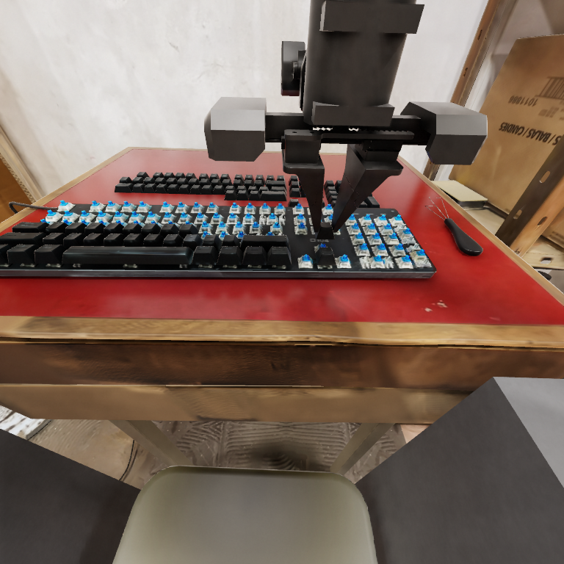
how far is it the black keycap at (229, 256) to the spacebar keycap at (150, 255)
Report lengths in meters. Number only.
0.072
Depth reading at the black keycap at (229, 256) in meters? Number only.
0.228
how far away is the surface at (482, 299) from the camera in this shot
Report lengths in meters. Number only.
0.233
